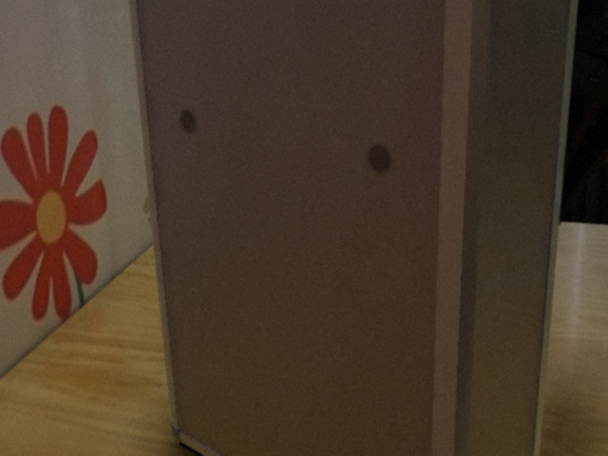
Q: depth from camera for pixel (192, 389)
(in centimeters) Format: JSON
A: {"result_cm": 44.6}
Q: Answer this for the image: pixel (181, 280) closer to the camera than pixel (488, 372)? Format: JSON
A: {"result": false}
Q: Let me know the depth of pixel (322, 28). (in centimeters) Format: JSON
A: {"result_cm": 31.3}
Q: Pixel (320, 29) — depth in centimeters? Format: JSON
A: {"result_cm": 31.4}
Q: For this image, determine the depth of pixel (459, 347). (in centimeters) Format: JSON
A: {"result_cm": 31.3}
Q: In this picture, how far from the camera is pixel (523, 165) in centimeters? Format: JSON
A: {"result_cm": 31.9}
Q: So how far is pixel (181, 280) from pixel (320, 29) in centimeters? Format: JSON
A: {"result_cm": 16.8}
